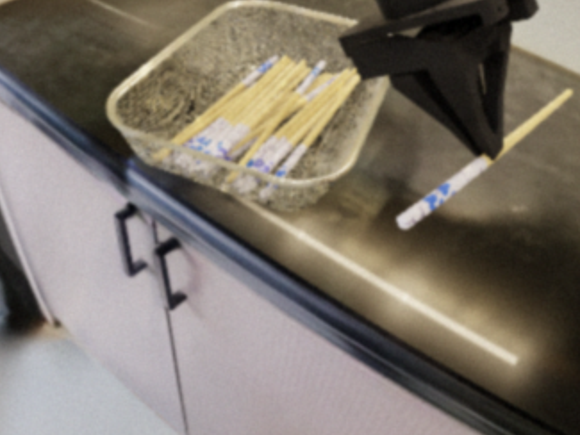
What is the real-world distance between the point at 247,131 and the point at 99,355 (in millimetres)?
811

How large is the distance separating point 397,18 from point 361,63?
0.038m

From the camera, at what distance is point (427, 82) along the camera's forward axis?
0.878ft

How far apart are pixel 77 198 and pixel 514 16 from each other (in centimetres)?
56.8

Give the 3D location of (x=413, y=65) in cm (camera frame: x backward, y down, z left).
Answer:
(-25.7, -7.7, -6.4)

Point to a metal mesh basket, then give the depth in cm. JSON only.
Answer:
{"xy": [329, 179], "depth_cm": 36.9}

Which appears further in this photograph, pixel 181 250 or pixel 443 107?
pixel 181 250

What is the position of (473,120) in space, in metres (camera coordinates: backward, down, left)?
(-0.268, -0.050, -0.099)

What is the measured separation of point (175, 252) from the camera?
0.540 m

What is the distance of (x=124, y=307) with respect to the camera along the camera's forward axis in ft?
2.499

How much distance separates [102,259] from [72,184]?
12.5cm

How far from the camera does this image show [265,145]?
46.9cm

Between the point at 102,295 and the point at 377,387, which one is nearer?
the point at 377,387

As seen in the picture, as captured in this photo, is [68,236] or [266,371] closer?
[266,371]

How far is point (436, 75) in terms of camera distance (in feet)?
0.820

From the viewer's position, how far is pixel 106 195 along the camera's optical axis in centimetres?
57.8

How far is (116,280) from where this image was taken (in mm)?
715

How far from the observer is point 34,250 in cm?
96.1
